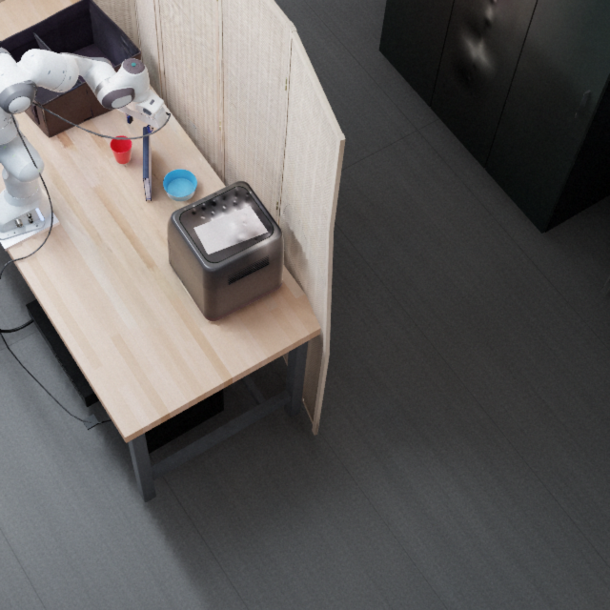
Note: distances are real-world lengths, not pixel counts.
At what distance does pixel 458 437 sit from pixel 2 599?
1799mm

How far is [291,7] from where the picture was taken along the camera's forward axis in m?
5.54

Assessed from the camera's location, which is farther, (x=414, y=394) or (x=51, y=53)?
(x=414, y=394)

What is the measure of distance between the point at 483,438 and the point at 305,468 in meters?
0.71

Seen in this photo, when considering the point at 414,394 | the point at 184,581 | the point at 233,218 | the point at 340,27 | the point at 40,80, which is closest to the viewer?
the point at 40,80

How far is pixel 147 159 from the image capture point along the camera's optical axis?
3.93 m

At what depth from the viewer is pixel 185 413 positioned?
4283mm

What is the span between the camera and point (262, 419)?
449.1cm

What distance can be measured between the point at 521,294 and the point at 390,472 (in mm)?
988

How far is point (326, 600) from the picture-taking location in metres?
4.16

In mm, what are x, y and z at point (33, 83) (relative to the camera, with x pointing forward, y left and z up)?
(3364, 790, 645)

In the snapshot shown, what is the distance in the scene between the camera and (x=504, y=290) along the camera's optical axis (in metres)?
4.83

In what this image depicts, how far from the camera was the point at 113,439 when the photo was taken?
4.42 m

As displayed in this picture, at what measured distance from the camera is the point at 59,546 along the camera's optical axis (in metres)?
4.21

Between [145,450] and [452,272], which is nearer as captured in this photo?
[145,450]

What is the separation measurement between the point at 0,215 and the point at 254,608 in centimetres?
164.1

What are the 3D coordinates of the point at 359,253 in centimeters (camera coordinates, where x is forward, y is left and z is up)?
(488.3, -23.2, 22.0)
